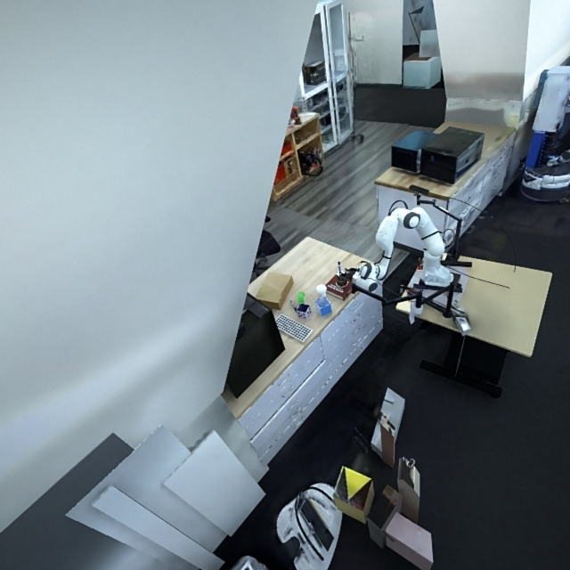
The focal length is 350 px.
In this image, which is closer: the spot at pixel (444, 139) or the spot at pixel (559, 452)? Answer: the spot at pixel (559, 452)
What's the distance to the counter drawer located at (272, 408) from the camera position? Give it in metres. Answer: 2.42m
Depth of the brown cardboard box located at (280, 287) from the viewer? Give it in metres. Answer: 2.77m
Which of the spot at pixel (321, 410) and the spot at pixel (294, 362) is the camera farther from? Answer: the spot at pixel (321, 410)
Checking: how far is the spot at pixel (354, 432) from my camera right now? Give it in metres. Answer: 2.81m
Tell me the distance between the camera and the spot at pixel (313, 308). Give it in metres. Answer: 2.66m
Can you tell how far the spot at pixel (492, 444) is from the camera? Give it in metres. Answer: 2.54m
